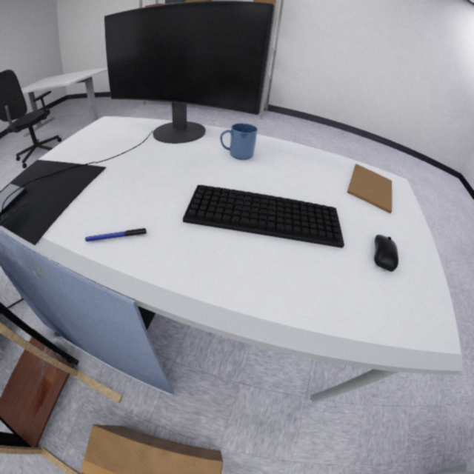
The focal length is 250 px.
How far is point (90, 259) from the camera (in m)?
0.43
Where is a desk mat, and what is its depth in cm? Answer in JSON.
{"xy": [54, 192], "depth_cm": 56.5}
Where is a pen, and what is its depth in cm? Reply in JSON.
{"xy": [101, 237], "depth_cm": 46.5}
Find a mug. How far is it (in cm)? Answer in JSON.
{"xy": [243, 142], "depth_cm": 68.2}
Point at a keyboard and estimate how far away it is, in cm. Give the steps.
Position in the image: (243, 204)
Edge pixels: (189, 202), (340, 227)
Span in pixels = √((340 - 189)² + (227 - 202)²) = 153 px
Physical span ≈ 35.2 cm
Distance = focal length · physical span / span in pixels = 250 · 35.2 / 153 = 57.5 cm
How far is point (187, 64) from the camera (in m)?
0.62
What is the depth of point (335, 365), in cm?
98.7
